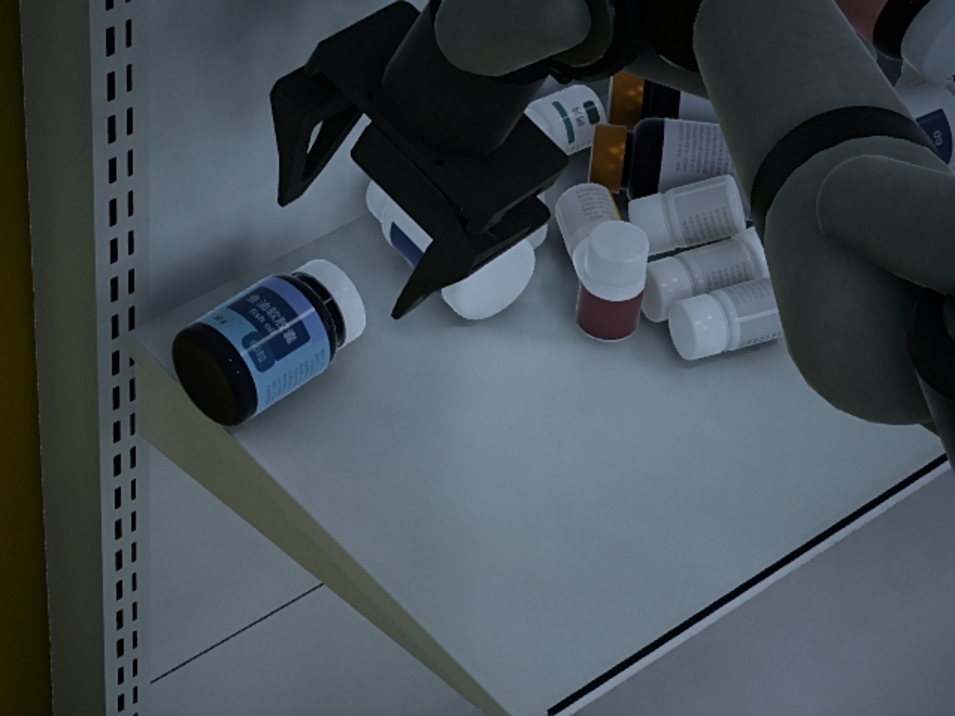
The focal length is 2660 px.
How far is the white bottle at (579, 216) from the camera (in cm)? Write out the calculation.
Actual size ~ 3.2 cm
Edge pixels: (561, 231), (610, 192)
Apparent size = sqrt((610 - 561)**2 + (231 - 192)**2) = 63 px
Depth = focal length * actual size / apparent size = 2660 * 3.2 / 63 = 135.1 cm
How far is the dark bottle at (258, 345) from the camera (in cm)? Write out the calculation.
Actual size ~ 8.1 cm
Edge pixels: (186, 393), (332, 298)
Apparent size = sqrt((332 - 186)**2 + (393 - 298)**2) = 174 px
Depth = focal length * actual size / apparent size = 2660 * 8.1 / 174 = 123.8 cm
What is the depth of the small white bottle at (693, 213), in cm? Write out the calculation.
Actual size ~ 4.1 cm
Edge pixels: (664, 221), (741, 202)
Apparent size = sqrt((741 - 664)**2 + (221 - 202)**2) = 79 px
Depth = focal length * actual size / apparent size = 2660 * 4.1 / 79 = 138.1 cm
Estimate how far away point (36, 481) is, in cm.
143.2
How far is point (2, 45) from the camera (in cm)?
120.5
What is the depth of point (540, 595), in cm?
118.6
